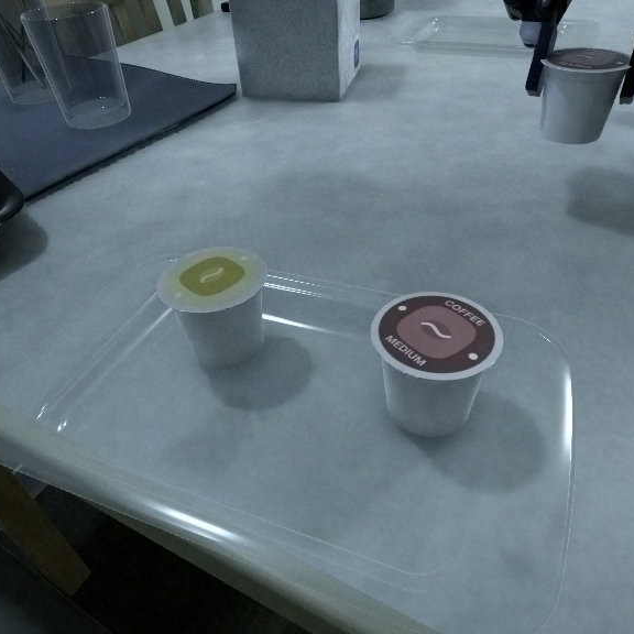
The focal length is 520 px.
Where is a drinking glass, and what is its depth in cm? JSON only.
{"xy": [90, 91], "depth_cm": 49.5}
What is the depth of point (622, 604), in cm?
17.1
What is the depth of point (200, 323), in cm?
23.2
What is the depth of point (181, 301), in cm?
22.8
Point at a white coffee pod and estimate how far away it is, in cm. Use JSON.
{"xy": [570, 95], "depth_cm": 29.8}
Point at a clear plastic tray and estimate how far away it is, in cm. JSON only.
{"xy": [504, 32], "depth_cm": 69.7}
